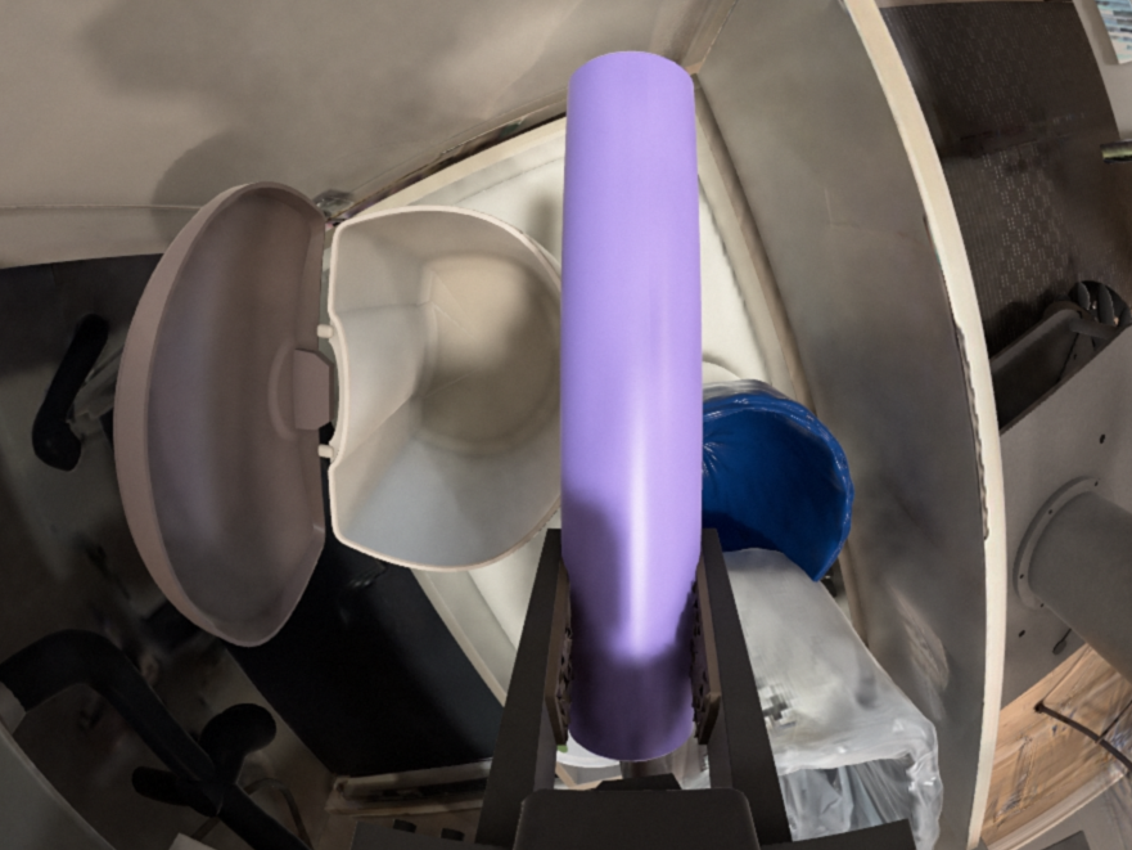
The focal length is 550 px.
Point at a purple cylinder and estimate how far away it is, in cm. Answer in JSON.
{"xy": [637, 670], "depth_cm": 10.9}
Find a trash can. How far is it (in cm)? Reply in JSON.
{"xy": [467, 470], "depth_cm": 55.8}
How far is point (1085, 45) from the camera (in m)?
0.620
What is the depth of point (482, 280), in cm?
54.8
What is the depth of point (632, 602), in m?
0.109
